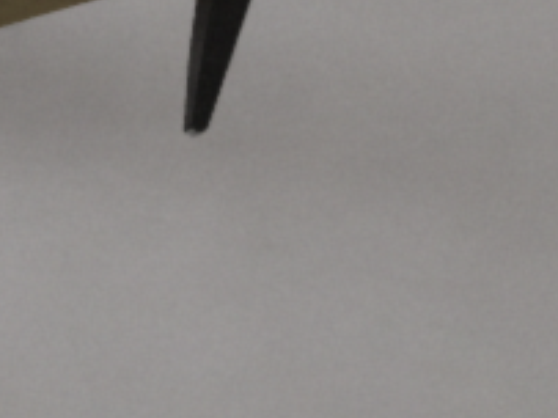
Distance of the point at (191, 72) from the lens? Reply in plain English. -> Somewhere near 0.543 m.
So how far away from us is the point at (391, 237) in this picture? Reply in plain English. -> The point at (391, 237) sits about 0.764 m away.
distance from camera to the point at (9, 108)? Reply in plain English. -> Estimated at 0.823 m.
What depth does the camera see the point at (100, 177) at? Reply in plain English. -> About 0.788 m from the camera.
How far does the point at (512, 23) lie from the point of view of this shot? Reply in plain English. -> Estimated at 0.895 m.
